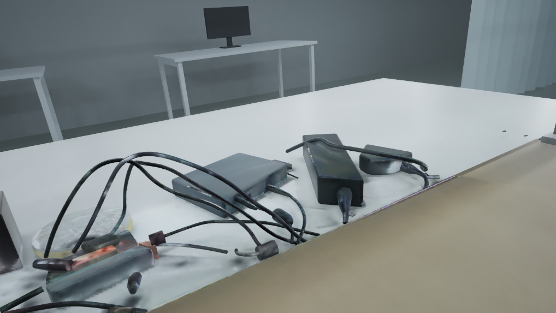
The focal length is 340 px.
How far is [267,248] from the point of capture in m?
0.376

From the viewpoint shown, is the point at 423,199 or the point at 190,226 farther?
the point at 423,199

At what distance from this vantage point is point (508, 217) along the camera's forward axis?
0.418 metres

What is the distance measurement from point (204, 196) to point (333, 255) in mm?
209

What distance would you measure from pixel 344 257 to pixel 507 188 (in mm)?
284

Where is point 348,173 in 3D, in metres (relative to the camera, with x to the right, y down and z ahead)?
(0.100, 0.024, 0.486)

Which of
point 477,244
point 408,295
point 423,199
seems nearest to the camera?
point 408,295

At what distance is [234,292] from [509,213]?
1.145 ft

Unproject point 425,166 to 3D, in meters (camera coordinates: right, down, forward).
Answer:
(0.217, 0.015, 0.506)

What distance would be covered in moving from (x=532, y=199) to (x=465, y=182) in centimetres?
8.2

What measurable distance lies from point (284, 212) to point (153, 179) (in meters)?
0.160

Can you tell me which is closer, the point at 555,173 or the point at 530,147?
the point at 555,173

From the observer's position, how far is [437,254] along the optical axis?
1.186 ft

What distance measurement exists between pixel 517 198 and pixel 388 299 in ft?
0.900

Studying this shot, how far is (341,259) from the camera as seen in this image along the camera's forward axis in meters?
0.365

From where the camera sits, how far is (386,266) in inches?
13.79

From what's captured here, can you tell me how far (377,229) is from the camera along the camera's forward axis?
0.411m

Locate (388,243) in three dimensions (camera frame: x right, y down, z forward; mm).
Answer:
(124, 98, 384)

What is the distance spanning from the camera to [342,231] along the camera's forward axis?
0.412 meters

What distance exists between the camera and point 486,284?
0.318 m

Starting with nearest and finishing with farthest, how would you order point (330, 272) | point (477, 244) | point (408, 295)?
point (408, 295), point (330, 272), point (477, 244)

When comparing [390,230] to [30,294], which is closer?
[30,294]

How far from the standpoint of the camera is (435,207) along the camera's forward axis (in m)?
0.449
